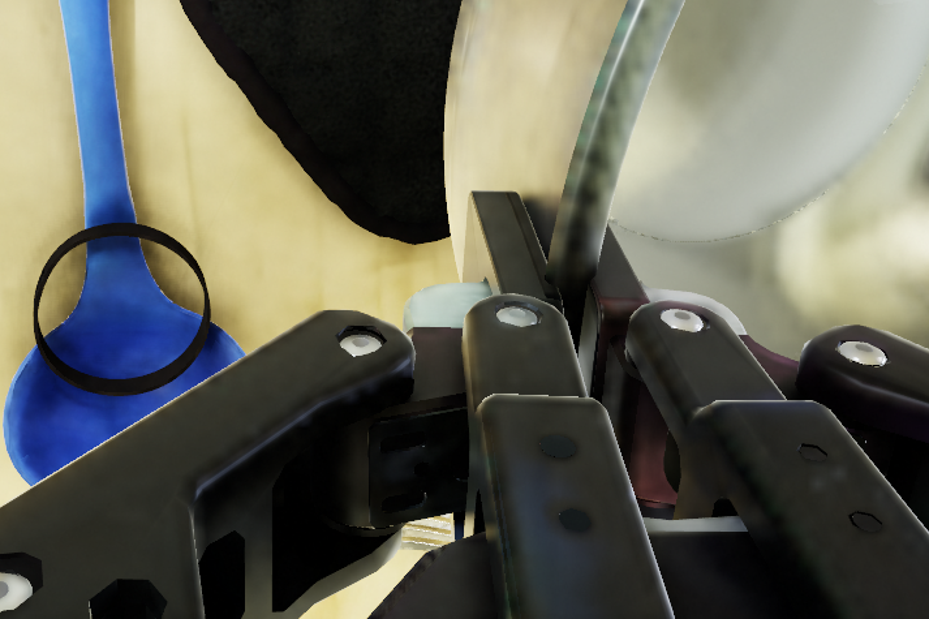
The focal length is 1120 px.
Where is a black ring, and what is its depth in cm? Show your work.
Pixel: (97, 387)
Opposite edges: (121, 222), (121, 396)
Size in pixels = 396 - 222 = 174 px
Physical size ≈ 6.0 cm
Depth = focal length × physical size / size in pixels = 1120 × 6.0 / 174 = 38.6 cm
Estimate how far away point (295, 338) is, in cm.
11.9
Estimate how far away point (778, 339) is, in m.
0.317
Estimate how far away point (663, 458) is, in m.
0.127
